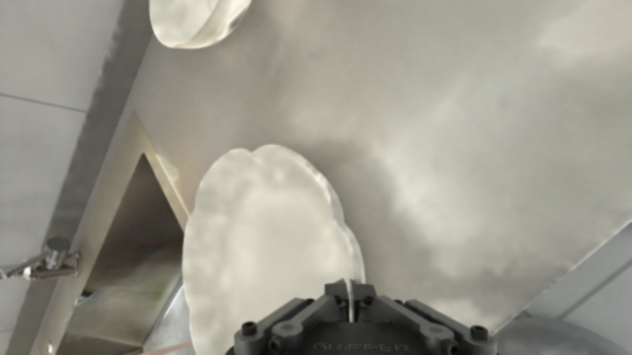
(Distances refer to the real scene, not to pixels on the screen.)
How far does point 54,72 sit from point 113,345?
654 millimetres

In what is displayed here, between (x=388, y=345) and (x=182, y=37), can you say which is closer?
(x=388, y=345)

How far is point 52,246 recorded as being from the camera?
1.915 ft

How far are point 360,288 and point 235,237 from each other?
18.1 cm

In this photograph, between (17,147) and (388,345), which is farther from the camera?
(17,147)

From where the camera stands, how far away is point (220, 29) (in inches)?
13.36

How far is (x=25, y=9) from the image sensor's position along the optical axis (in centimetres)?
42.5

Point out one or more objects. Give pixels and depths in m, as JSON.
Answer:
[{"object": "silver tap", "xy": [56, 266], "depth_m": 0.601}]

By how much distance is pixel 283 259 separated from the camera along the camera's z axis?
284 millimetres

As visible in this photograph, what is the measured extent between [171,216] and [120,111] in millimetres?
209

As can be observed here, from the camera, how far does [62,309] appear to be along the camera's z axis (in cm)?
68.6

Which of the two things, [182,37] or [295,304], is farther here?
[182,37]

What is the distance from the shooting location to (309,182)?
0.26 m

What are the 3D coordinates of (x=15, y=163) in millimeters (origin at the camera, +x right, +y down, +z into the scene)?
(-495, -24, 534)

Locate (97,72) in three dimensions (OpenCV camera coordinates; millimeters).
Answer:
(-350, -168, 519)

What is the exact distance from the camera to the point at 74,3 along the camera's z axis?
44.9cm

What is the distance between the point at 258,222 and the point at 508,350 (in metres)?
0.63

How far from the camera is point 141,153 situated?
50.7 centimetres
